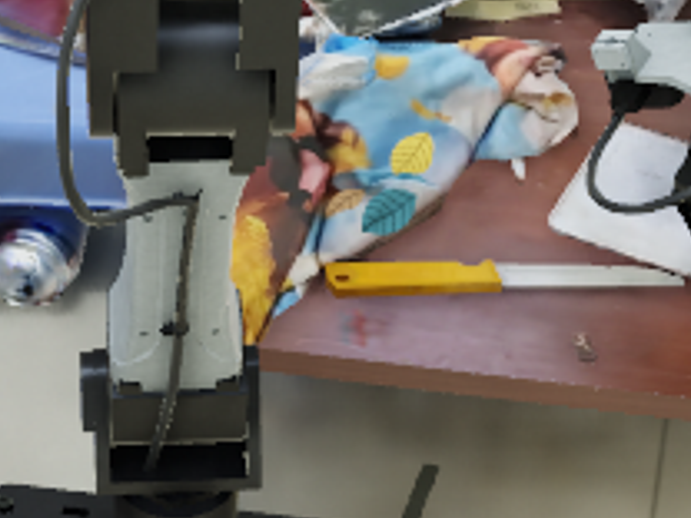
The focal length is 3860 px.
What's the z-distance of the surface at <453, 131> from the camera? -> 2.23 metres
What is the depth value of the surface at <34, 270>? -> 2.34 metres
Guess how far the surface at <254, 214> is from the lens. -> 2.16 metres
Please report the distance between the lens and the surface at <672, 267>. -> 2.17 metres
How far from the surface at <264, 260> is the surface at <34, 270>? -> 0.25 metres
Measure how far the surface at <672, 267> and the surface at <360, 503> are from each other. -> 0.24 metres
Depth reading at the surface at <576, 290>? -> 2.15 metres
